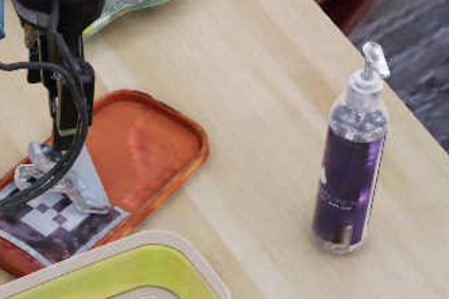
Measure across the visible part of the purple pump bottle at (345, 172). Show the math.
Actual span: about 4.7 cm
Opposite edges: (321, 168), (377, 179)
Span in pixels = sqrt((377 - 321)^2 + (179 - 168)^2) = 57 px
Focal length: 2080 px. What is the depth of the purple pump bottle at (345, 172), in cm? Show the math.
Distance = focal length * actual span / span in pixels = 2080 * 4.7 / 57 = 171.5 cm
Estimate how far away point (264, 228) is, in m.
1.77
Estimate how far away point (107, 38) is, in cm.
192.8
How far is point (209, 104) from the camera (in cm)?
187.2
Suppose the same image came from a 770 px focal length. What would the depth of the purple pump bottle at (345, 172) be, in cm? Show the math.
Distance = focal length * actual span / span in pixels = 770 * 4.7 / 57 = 63.5 cm
